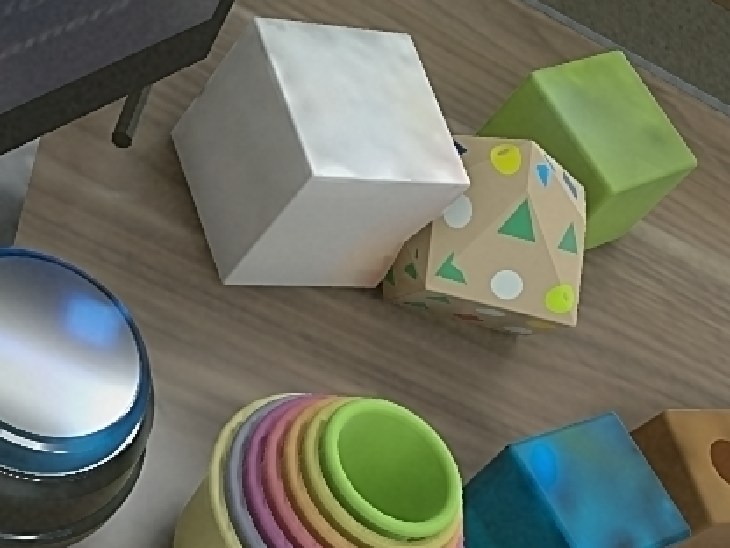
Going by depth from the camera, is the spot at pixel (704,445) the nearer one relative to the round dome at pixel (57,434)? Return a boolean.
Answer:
False
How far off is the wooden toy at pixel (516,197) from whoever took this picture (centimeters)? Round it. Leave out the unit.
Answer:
65
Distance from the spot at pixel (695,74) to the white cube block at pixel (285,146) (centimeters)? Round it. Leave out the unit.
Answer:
185
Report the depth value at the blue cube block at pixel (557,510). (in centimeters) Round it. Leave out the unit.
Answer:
59
